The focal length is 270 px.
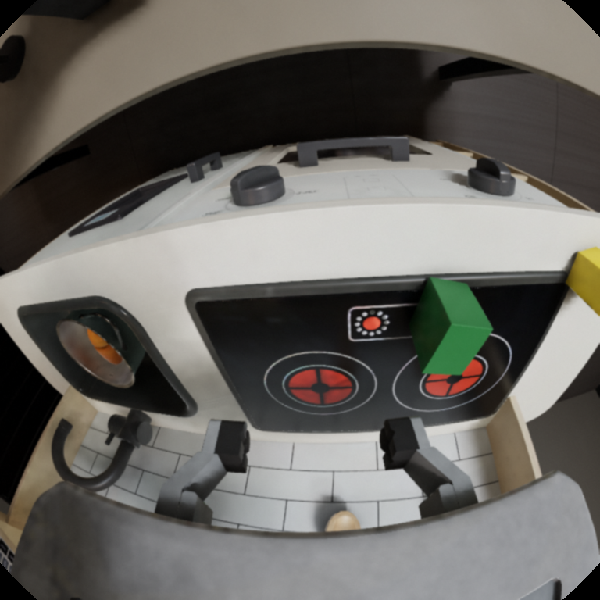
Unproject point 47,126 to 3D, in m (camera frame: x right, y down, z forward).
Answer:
(-0.308, -0.211, 0.183)

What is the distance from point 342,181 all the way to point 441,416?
9.37 inches

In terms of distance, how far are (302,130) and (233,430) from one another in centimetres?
64.4

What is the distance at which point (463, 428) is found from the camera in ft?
0.86

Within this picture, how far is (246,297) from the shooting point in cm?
16.2

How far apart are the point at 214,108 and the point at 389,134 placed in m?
0.42

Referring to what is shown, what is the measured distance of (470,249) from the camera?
0.13m

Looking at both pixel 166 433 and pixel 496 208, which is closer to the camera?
pixel 496 208

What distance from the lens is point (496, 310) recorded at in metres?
0.15

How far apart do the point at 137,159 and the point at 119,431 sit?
697 millimetres

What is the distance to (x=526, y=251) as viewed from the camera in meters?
0.12

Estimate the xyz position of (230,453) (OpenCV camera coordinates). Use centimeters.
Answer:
(-2.5, 5.5, 8.6)

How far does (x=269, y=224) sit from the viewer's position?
5.34 inches

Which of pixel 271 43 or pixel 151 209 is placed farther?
pixel 151 209

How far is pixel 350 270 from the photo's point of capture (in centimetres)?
14.8

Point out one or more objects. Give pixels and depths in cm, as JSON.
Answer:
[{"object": "faucet", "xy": [57, 457], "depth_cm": 21.7}, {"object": "control knob", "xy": [254, 180], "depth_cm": 17.5}, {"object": "green block", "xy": [453, 314], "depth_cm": 11.5}]

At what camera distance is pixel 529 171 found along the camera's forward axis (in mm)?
516

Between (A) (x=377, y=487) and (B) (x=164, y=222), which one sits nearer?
(B) (x=164, y=222)
